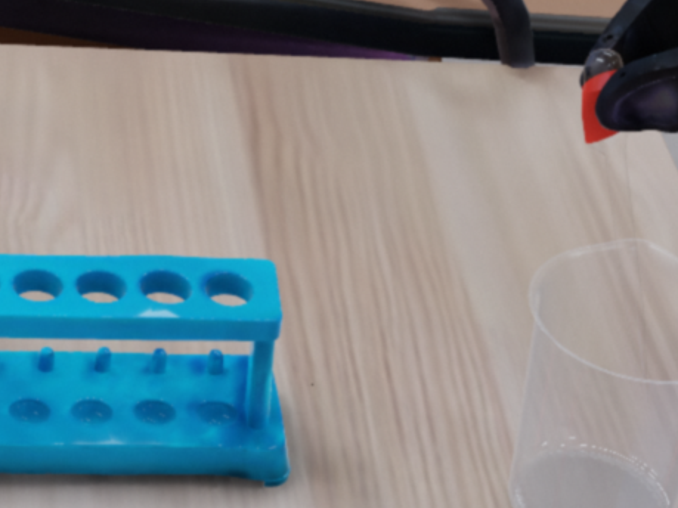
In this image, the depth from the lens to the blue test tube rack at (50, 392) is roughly 81.3 centimeters.
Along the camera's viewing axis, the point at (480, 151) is 101.3 centimeters out.
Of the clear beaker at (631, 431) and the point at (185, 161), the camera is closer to the clear beaker at (631, 431).
